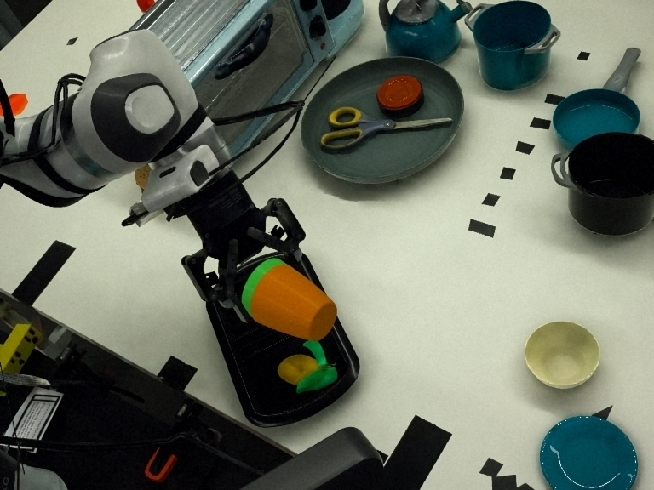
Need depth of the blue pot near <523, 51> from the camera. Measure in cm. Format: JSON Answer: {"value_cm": 112.0}
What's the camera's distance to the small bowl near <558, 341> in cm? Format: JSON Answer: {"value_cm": 92.1}
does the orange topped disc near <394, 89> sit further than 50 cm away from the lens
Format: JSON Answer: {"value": true}
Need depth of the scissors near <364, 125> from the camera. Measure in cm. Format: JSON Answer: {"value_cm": 120.2}
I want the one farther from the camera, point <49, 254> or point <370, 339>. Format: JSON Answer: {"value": "point <49, 254>"}
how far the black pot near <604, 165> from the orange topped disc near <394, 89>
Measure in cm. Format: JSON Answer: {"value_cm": 34.5}
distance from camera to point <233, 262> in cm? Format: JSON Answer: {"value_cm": 90.6}
